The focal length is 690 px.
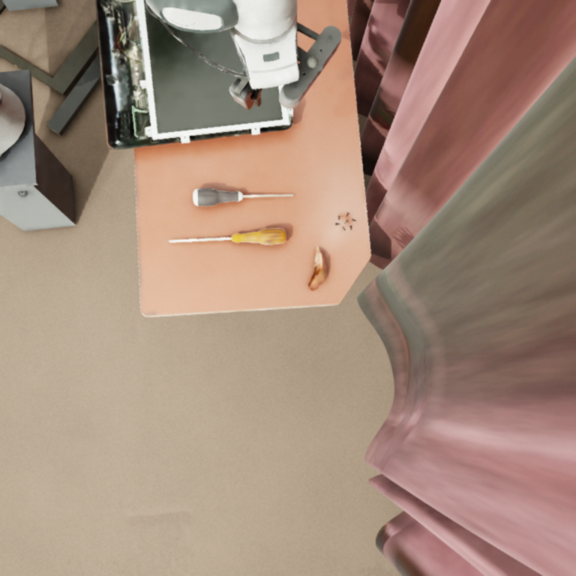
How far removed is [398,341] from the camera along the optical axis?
1.421 metres

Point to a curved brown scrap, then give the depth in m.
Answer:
(321,274), 1.270 m

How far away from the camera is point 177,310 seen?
1.271 m

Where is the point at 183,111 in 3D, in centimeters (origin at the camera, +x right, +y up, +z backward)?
(-19.6, 33.0, -129.3)

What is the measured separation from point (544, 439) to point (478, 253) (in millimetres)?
218

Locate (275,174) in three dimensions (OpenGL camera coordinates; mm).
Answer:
(-24, 217, -1319)

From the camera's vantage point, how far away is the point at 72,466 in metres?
1.677

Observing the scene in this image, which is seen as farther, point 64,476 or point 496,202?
point 64,476

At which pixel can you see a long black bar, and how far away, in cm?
[69, 109], 180.7 cm

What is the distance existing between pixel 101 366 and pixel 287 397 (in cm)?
46.9

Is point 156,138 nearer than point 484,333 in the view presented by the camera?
No

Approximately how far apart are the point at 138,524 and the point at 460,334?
1.027 m

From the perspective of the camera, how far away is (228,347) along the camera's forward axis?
68.30 inches

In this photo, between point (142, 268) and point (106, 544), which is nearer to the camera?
point (142, 268)

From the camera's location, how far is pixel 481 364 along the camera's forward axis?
0.923 metres

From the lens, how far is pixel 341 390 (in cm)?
172.4

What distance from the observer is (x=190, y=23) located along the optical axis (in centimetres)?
81.3

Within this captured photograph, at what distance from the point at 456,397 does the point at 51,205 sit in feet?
3.422

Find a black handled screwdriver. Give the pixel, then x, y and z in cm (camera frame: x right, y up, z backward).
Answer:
(208, 195), at (-14.6, 17.1, -127.7)

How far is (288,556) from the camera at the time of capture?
1.655 metres
